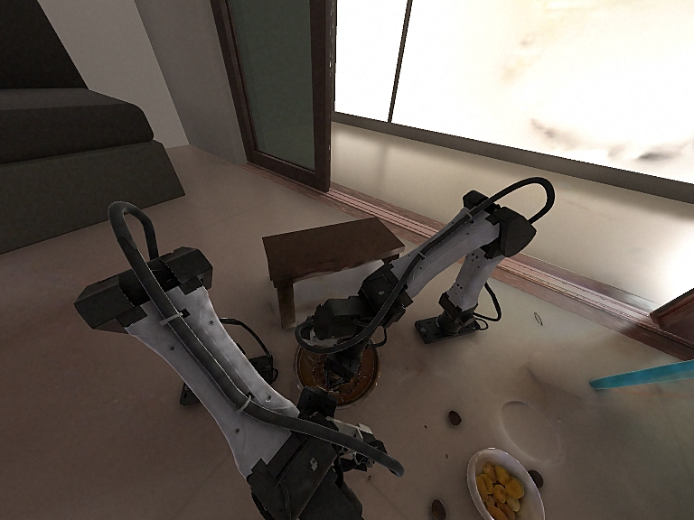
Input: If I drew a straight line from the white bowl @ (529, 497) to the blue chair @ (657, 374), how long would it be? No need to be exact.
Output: Around 16 inches.
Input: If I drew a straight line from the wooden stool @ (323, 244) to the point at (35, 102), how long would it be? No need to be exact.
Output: Around 49 inches.
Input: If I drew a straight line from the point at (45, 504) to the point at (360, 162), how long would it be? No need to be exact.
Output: Around 80 inches.
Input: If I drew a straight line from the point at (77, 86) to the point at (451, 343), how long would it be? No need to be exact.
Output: Around 84 inches.
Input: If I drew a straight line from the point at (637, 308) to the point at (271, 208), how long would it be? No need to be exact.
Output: Around 63 inches.
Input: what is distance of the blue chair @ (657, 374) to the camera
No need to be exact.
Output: Around 19 inches.
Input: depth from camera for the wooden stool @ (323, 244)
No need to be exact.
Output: Around 26 inches.
